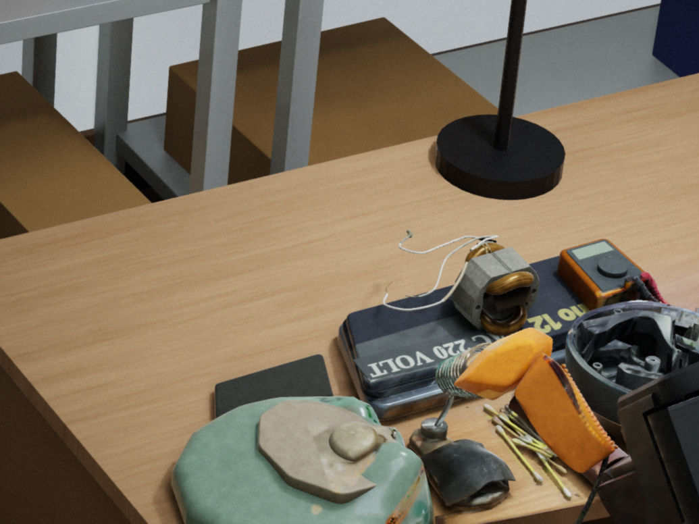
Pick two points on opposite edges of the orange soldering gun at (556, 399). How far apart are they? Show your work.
Actual size ≈ 12.0 cm
Edge pixels: (484, 348), (609, 436)
Size in pixels = √((609 − 484)² + (436 − 348)²) = 153 px
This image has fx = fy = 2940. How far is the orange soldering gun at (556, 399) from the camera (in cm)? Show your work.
Depth = focal length × actual size / size in pixels = 2940 × 12.0 / 153 = 230.6 cm
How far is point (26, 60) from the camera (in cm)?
342.9
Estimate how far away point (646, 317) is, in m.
2.366
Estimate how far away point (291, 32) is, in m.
3.084
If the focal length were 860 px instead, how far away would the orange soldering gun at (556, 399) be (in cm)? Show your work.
Depth = focal length × actual size / size in pixels = 860 × 12.0 / 153 = 67.5 cm
